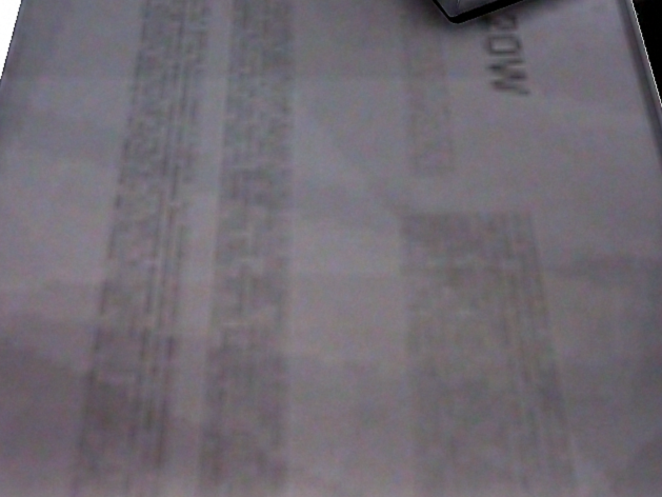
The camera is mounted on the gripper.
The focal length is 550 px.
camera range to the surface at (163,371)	0.05 m
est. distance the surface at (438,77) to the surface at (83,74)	0.04 m
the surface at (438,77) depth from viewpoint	0.07 m
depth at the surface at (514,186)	0.06 m
